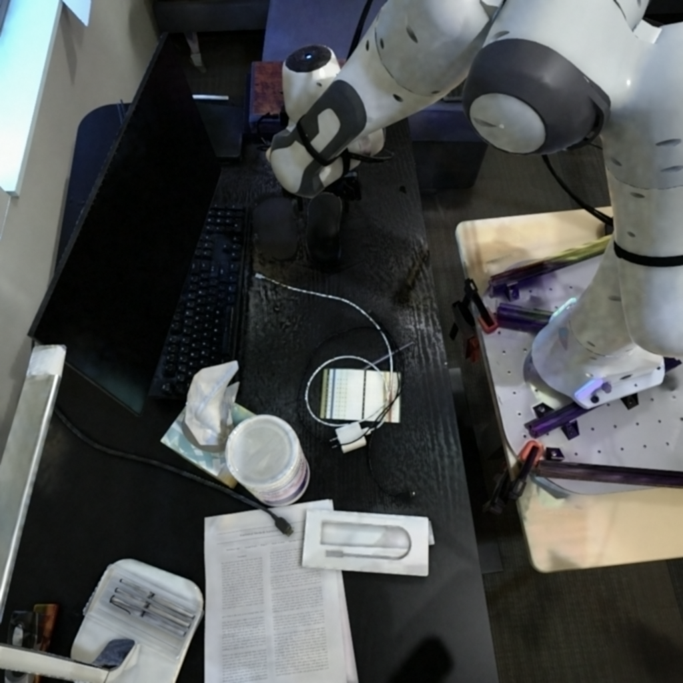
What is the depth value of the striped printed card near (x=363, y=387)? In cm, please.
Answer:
102.0 cm
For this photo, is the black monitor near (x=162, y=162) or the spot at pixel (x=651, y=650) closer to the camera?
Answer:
The black monitor near (x=162, y=162)
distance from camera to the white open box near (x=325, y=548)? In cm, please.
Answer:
89.6 cm
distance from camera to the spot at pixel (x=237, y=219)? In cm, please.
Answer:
115.1 cm
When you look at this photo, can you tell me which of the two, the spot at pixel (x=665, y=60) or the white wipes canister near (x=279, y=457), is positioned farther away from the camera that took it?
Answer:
The white wipes canister near (x=279, y=457)
